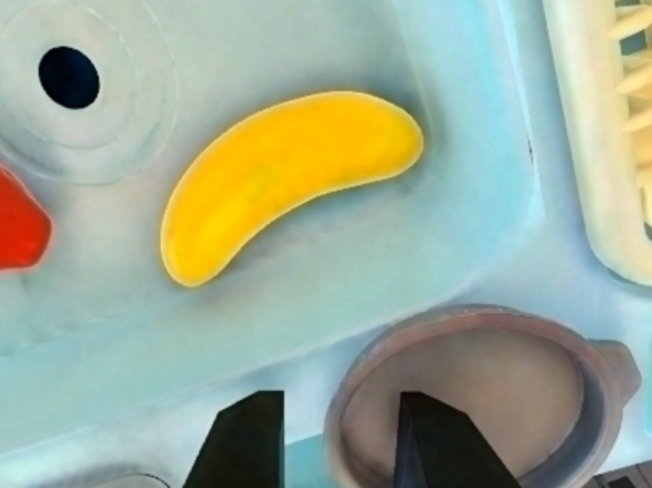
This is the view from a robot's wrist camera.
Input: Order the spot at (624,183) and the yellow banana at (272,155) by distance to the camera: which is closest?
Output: The spot at (624,183)
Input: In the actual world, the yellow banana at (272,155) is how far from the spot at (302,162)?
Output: 0.8cm
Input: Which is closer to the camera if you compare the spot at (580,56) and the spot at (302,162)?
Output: The spot at (580,56)
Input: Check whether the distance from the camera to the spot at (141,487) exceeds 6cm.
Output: Yes
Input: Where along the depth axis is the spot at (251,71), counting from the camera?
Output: 13.9cm
